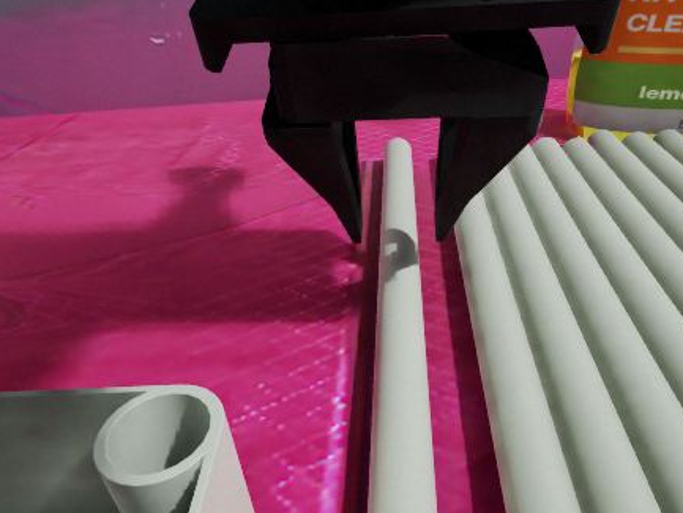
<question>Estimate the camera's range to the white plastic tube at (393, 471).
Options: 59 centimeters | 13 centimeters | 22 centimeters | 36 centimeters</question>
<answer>13 centimeters</answer>
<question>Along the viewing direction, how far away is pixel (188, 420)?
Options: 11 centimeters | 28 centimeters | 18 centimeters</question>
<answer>11 centimeters</answer>
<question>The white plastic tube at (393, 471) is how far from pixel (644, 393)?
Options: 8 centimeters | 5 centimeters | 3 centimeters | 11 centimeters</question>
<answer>8 centimeters</answer>
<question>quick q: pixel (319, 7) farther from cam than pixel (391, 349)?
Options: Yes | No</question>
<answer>No</answer>
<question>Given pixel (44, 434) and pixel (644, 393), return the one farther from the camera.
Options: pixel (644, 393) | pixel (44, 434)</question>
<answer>pixel (644, 393)</answer>
